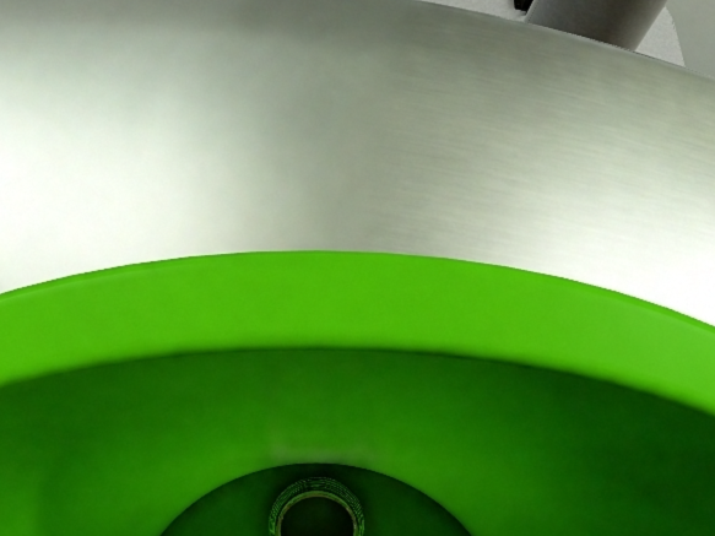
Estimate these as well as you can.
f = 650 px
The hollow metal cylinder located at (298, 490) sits 34.1 cm from the camera.
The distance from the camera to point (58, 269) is 40.1 cm.
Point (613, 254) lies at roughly 42.8 cm from the camera.
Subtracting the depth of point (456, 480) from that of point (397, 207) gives 18.8 cm.
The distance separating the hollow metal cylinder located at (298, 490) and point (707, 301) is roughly 31.5 cm.
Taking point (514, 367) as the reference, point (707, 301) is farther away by 35.4 cm.
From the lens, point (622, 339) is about 6.9 cm away.
